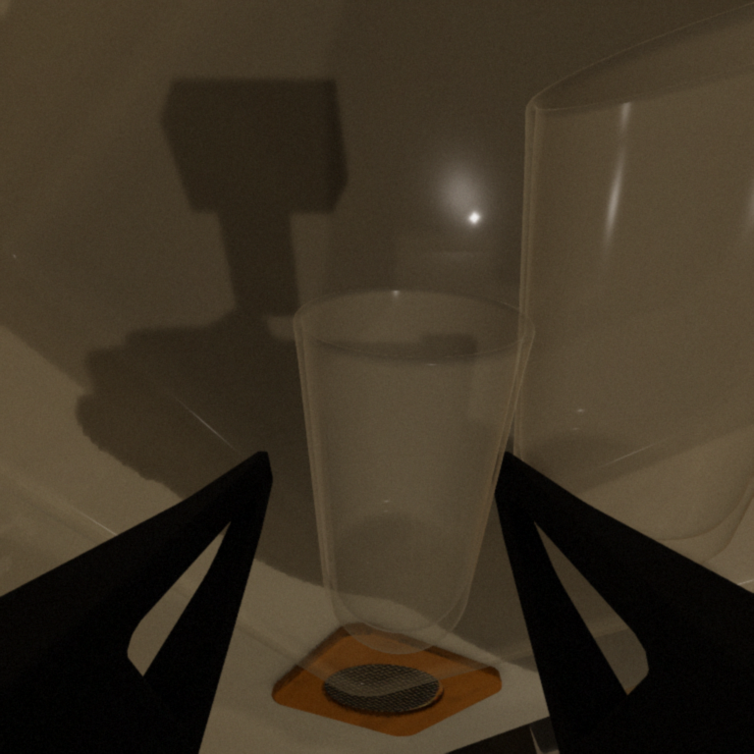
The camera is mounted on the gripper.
Teleop here, how wide is the clear glass located at [429, 488] so I can set the jaws, in centimetres? Answer in JSON.
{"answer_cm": 5.3}
Distance of the clear glass located at [429, 488] from the lens, in centimetres? Answer in JSON.
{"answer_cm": 7.8}
How long is the clear glass located at [429, 488] in reality, in centimetres? Answer in JSON.
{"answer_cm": 12.3}
